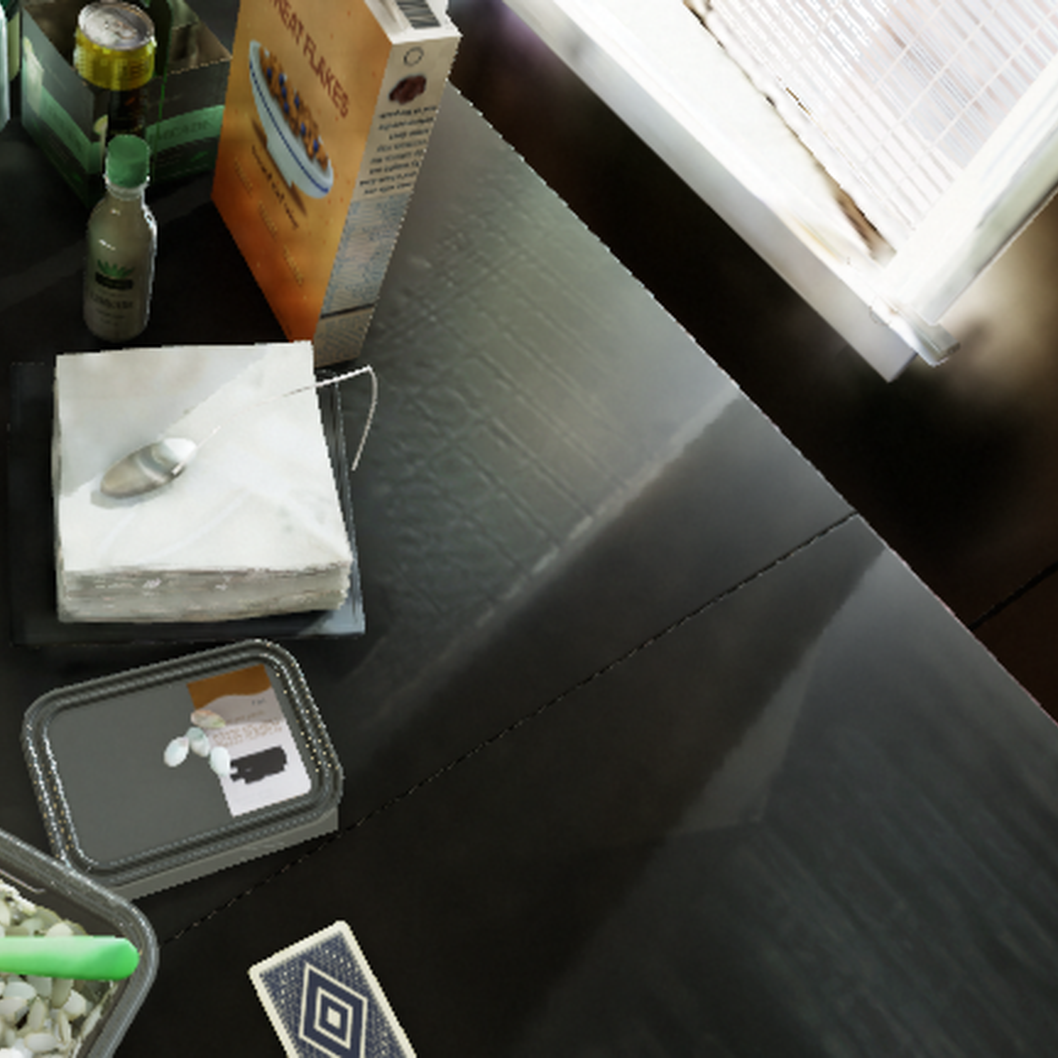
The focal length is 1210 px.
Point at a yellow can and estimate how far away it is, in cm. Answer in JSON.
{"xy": [116, 52], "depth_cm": 85.5}
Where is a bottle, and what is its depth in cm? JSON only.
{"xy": [126, 273], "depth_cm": 83.1}
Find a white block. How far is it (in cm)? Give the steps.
Pixel: (246, 498)
Edge pixels: (54, 489), (333, 478)
Apparent size = sqrt((333 - 54)^2 + (489 - 478)^2) = 279 px
Real size: about 17.0 cm
Depth = focal length * real size / apparent size = 1210 * 17.0 / 279 = 73.7 cm
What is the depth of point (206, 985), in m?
0.663
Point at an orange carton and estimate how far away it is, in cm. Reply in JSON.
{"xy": [300, 77], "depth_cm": 79.8}
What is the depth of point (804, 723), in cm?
84.2
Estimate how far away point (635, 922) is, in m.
0.736
